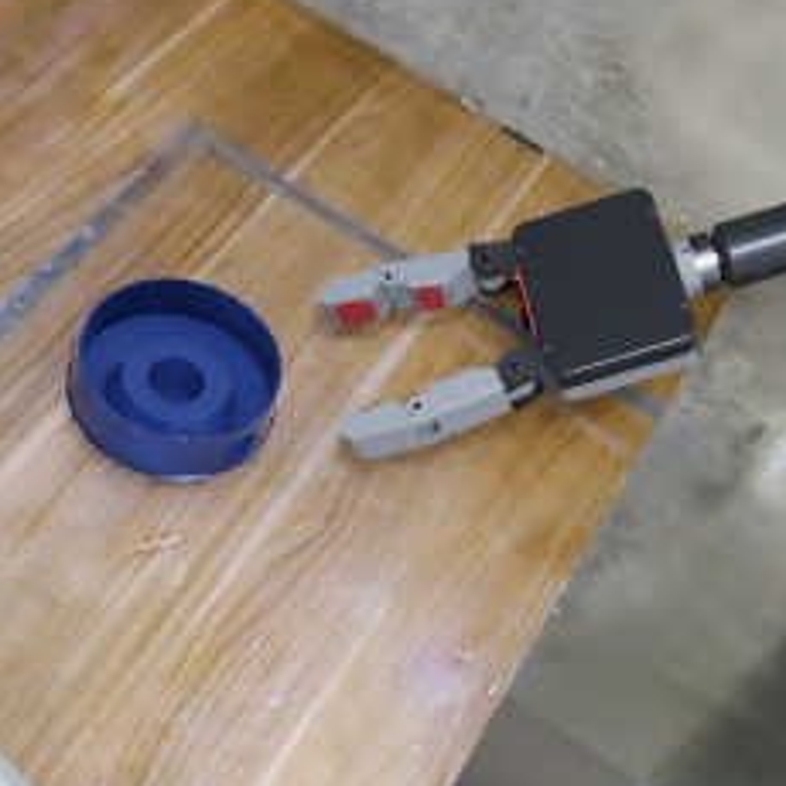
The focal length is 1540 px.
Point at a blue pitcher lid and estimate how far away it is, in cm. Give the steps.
Pixel: (196, 350)
Opposite edges: (75, 354), (276, 404)
Size in pixels = √((276 − 75)² + (404 − 354)²) = 207 px
Real size ≈ 15.7 cm
Distance from the camera = focal length × real size / size in pixels = 1540 × 15.7 / 207 = 116.8 cm
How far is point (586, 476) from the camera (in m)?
1.276
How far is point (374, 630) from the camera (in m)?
1.135
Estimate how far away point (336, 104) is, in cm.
144.3
